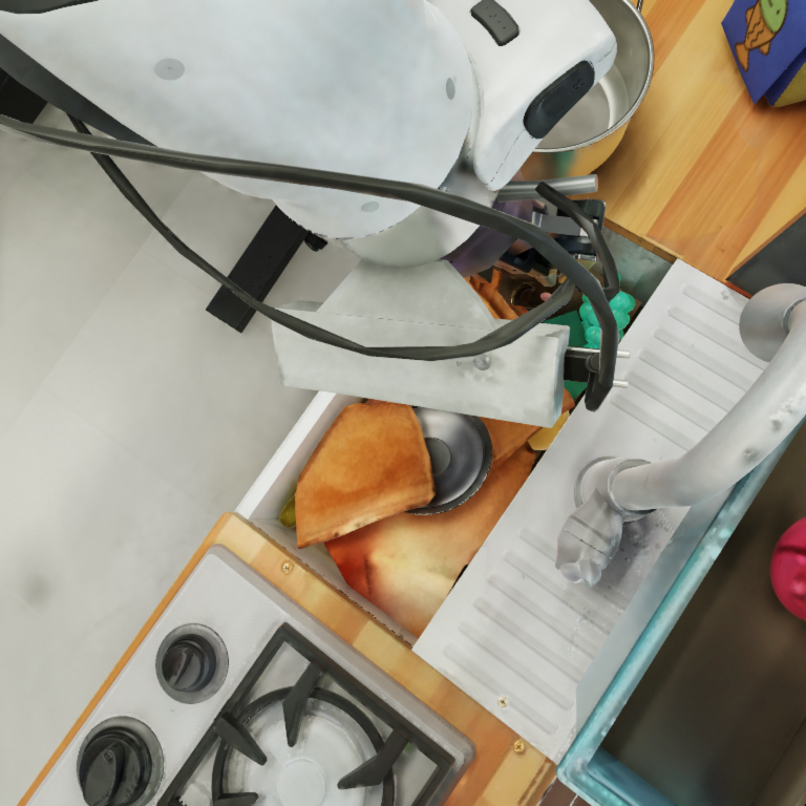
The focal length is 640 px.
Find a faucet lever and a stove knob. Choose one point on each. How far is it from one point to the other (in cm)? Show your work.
Faucet lever: pixel (584, 543), depth ~ 36.2 cm
Stove knob: pixel (107, 773), depth ~ 40.0 cm
Offset across the image ~ 32.5 cm
Depth offset = 40.0 - 36.2 = 3.8 cm
Total distance = sqrt(offset across the image**2 + depth offset**2) = sqrt(32.5**2 + 3.8**2) = 32.7 cm
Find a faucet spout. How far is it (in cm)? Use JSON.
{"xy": [708, 463], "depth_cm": 22.9}
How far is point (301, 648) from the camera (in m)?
0.41
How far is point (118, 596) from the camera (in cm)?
104.9
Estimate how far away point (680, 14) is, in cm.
47.5
